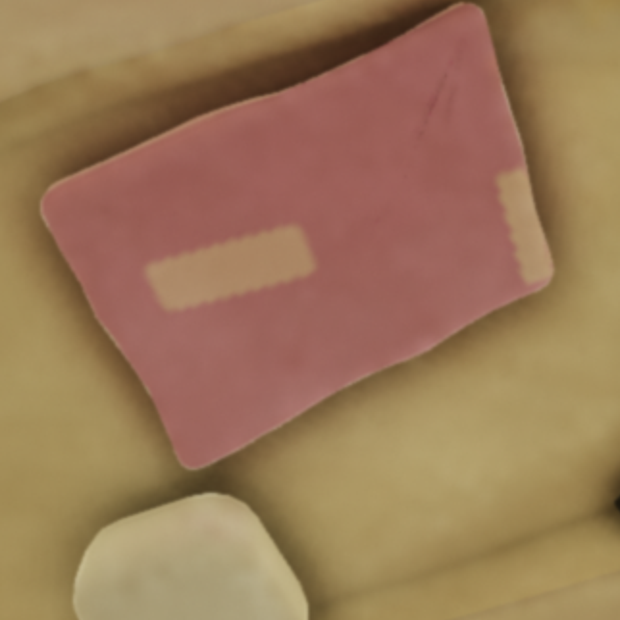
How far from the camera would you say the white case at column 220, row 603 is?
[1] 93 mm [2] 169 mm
[2] 169 mm
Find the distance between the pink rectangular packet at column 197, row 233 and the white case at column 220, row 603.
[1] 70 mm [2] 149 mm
[1] 70 mm
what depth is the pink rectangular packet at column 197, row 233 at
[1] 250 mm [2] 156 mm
[2] 156 mm
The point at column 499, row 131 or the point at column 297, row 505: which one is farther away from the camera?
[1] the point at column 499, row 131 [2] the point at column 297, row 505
[2] the point at column 297, row 505
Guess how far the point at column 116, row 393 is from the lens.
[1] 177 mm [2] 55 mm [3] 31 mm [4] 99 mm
[1] 177 mm
